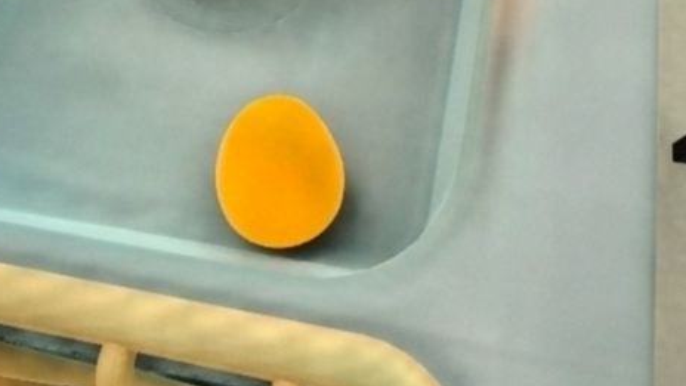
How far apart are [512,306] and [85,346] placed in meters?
0.065

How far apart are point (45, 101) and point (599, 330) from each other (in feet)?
0.512

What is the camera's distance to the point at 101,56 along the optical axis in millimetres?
159

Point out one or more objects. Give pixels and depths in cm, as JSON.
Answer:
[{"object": "yellow egg-shaped toy", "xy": [283, 207], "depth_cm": 11.5}, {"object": "yellow dish rack", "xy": [228, 348], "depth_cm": 7.0}]

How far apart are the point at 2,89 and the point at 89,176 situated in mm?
41

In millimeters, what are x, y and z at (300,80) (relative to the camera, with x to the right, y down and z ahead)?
(-12, -33, 152)

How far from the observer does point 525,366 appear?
0.076 m

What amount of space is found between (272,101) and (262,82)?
4.7cm

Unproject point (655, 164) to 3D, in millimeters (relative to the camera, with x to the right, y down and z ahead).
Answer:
(52, -5, 85)

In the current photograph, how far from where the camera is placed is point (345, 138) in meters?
0.146

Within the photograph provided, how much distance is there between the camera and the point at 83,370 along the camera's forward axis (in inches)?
4.41

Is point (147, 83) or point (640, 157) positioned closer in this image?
point (640, 157)

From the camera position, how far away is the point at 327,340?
0.229 feet

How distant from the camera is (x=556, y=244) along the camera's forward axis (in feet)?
0.266

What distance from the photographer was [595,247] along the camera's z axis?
3.18 inches

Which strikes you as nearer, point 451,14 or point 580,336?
point 580,336

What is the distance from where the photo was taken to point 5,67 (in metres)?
0.159
